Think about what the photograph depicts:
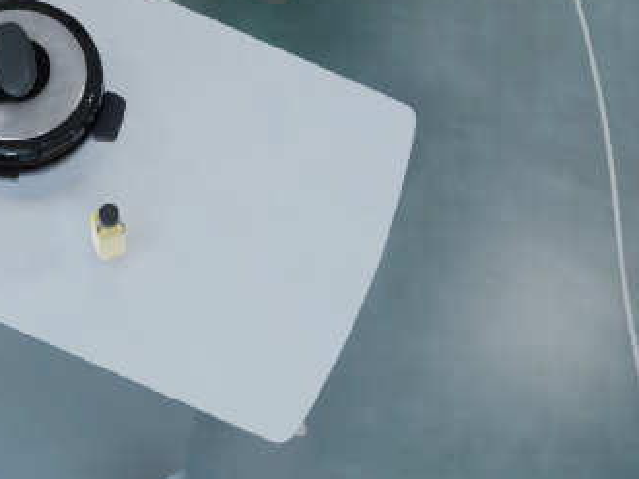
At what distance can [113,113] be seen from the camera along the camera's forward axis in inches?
69.44

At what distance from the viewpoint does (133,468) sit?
212.9 cm

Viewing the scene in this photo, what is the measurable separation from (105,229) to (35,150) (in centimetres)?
16.0

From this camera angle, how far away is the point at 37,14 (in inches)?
67.68

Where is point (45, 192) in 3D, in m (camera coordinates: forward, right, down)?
(1.868, -0.434, -0.073)

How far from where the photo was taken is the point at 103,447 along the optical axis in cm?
212.9

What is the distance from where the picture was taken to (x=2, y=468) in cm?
209.3

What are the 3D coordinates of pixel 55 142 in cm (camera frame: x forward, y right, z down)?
(168.6, -37.9, -13.9)

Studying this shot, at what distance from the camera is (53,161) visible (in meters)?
1.72

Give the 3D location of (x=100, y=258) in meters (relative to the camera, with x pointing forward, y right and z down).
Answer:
(1.894, -0.350, 0.031)

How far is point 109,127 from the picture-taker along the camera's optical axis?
1.76 m

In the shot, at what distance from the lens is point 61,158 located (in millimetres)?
1721

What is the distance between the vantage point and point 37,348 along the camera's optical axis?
84.57 inches
